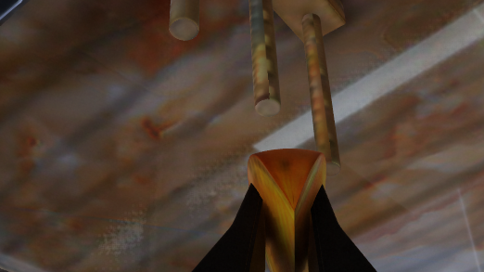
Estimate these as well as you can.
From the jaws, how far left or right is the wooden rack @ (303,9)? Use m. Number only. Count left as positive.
-0.006
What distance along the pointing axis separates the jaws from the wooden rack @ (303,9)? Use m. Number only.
0.141
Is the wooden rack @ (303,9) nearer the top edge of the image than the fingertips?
yes
